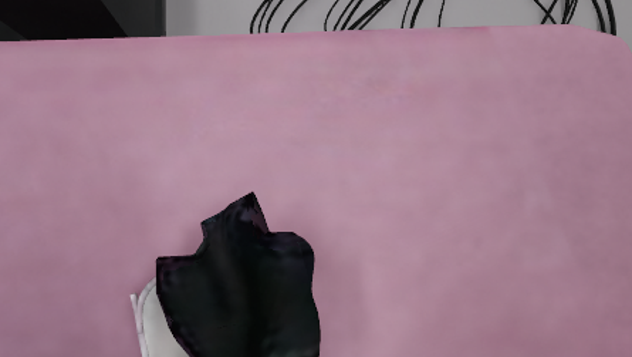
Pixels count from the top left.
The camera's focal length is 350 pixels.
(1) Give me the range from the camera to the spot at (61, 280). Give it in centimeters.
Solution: 17.7 centimeters
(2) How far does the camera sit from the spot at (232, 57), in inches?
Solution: 8.1 inches
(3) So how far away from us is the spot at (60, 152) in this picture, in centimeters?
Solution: 18.0 centimeters
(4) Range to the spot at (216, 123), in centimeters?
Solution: 20.1 centimeters
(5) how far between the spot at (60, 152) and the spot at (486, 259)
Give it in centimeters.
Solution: 26.0 centimeters
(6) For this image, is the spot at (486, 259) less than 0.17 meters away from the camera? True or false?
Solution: false
